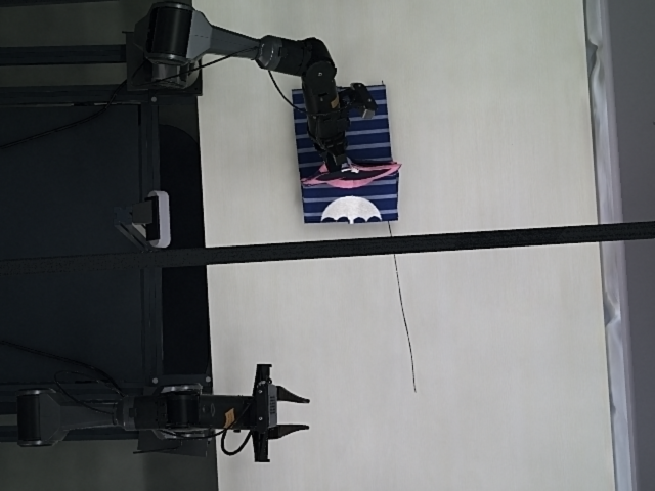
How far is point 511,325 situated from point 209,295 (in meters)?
0.539

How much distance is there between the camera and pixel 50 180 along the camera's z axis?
4.641m

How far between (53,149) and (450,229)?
2.394ft

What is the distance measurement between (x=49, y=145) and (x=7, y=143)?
0.249 ft

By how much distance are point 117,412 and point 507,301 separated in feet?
2.520

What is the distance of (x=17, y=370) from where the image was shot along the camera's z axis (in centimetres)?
461.5

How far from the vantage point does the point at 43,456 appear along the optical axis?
17.370ft

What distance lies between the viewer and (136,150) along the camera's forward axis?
4644 millimetres

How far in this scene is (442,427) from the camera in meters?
4.561

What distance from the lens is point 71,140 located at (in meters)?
4.647

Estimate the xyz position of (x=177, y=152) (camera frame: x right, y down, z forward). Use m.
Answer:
(-0.300, -0.186, 5.164)

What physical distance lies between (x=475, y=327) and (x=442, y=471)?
10.24 inches

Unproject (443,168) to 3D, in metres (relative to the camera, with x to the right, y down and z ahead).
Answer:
(0.207, -0.138, 4.597)

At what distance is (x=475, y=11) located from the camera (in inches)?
181.84

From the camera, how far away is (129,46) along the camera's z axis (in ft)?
15.036

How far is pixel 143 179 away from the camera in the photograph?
4.646m

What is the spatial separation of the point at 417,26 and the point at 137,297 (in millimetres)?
698

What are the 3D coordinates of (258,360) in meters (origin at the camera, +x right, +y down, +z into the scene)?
(-0.123, 0.204, 4.575)
